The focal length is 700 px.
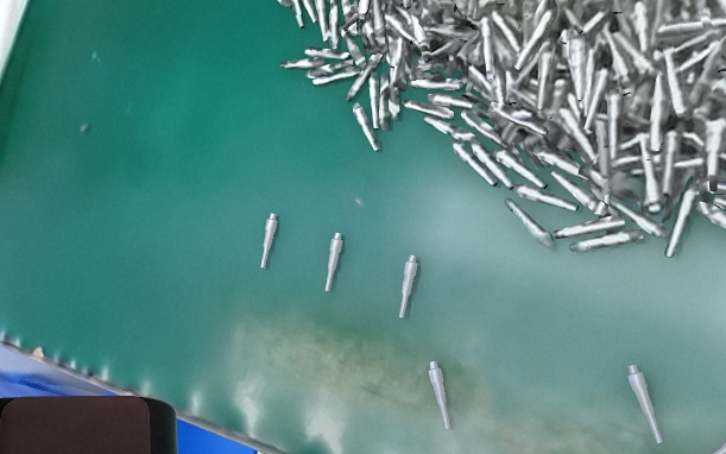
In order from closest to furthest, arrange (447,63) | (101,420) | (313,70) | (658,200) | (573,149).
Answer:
(101,420) → (658,200) → (573,149) → (447,63) → (313,70)

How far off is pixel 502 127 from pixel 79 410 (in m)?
0.205

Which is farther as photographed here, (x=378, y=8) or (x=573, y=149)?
(x=378, y=8)

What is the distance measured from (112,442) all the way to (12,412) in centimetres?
1.4

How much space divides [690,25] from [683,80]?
19mm

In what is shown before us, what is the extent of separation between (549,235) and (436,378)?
0.070m

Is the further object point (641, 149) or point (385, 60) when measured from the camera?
point (385, 60)

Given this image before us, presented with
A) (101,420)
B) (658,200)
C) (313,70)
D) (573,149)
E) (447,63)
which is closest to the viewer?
(101,420)

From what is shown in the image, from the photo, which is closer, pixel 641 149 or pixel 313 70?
pixel 641 149

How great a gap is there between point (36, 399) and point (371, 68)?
0.237 meters

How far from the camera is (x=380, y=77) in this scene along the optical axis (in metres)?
0.312

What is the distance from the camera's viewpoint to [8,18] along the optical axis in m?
0.492

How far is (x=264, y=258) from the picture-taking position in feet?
1.091

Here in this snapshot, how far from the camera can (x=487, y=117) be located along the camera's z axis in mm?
280

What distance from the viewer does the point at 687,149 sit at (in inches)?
9.20

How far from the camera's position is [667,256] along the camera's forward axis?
0.234 m

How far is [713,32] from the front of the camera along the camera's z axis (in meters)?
0.229

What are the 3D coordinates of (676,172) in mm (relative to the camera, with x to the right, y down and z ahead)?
(107, -18, 235)

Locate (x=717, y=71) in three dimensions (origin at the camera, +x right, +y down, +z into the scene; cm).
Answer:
(11.6, -5.1, 22.7)

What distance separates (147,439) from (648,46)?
213 millimetres

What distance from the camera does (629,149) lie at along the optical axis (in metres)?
0.244

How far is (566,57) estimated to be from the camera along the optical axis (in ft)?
0.853

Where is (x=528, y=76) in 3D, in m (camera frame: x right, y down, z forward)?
(0.063, -0.058, 0.268)
